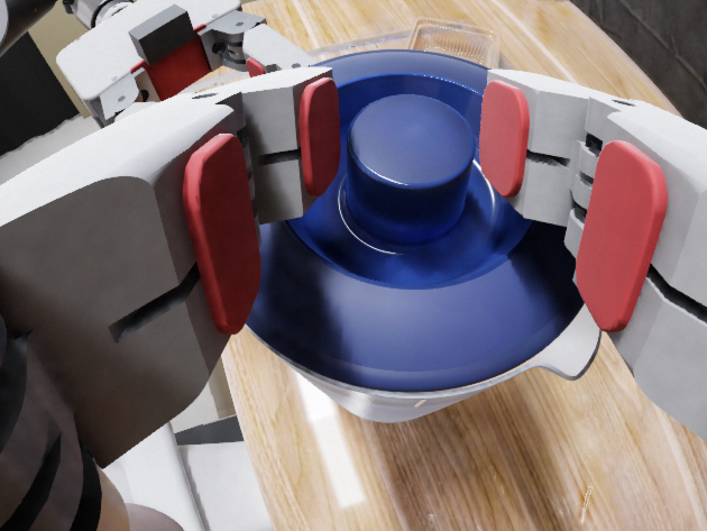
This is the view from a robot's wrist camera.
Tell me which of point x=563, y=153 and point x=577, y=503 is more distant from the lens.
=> point x=577, y=503
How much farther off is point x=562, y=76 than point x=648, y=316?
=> approx. 20.0 inches
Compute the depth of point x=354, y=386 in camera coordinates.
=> approx. 5.2 inches
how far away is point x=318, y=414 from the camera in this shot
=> approx. 14.8 inches
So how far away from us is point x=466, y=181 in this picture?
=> approx. 5.6 inches
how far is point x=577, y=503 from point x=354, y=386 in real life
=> approx. 13.2 inches
